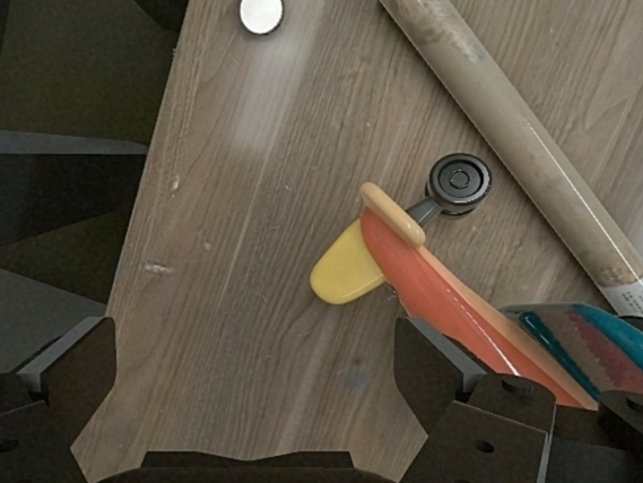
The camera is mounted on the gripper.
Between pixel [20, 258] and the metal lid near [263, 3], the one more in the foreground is the metal lid near [263, 3].
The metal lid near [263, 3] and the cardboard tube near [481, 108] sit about 8 inches from each other.
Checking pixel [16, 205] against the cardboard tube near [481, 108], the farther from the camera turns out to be pixel [16, 205].
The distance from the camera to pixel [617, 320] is 7 inches.
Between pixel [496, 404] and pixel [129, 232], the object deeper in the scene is pixel [129, 232].
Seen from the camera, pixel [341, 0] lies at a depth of 13 inches.
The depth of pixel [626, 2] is 14 inches.
